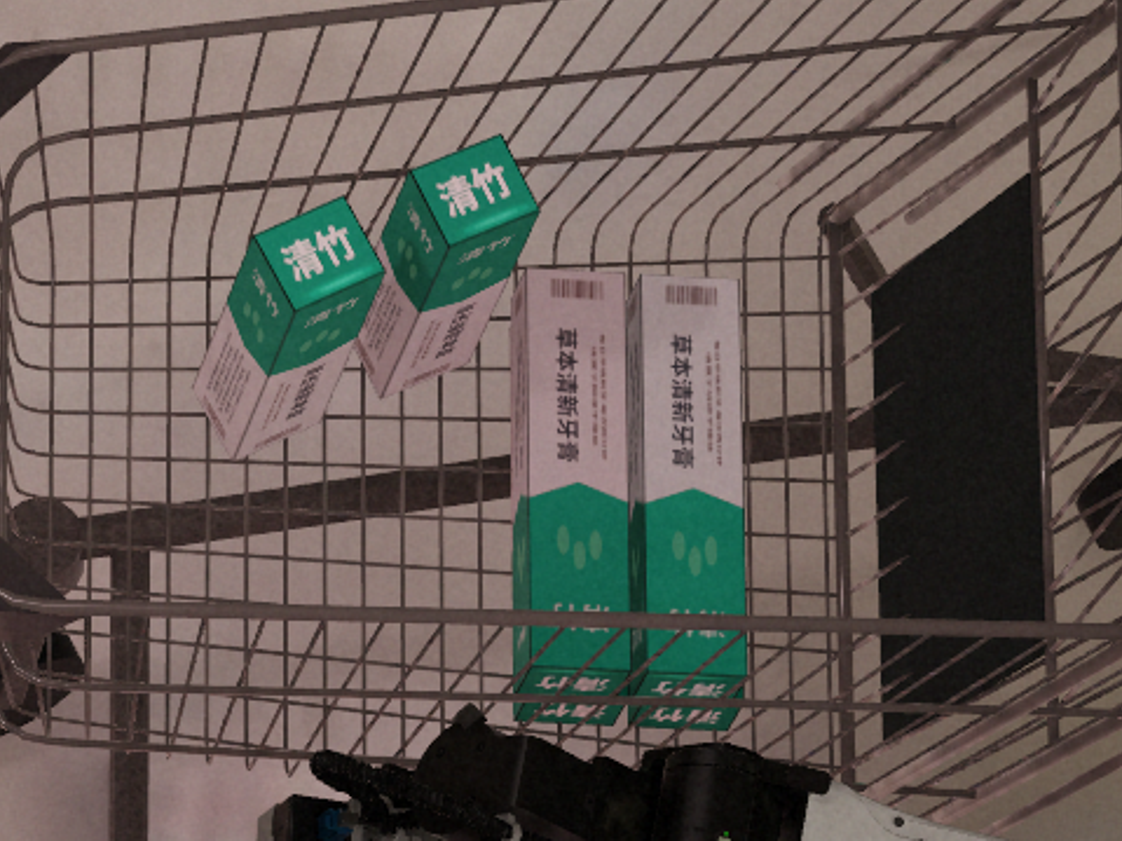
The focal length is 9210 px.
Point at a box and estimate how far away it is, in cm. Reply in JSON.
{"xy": [593, 551], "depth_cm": 474.8}
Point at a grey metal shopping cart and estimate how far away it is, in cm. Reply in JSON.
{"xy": [982, 371], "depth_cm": 475.1}
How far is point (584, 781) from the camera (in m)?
4.237
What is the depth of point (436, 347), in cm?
481.3
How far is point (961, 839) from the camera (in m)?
4.243
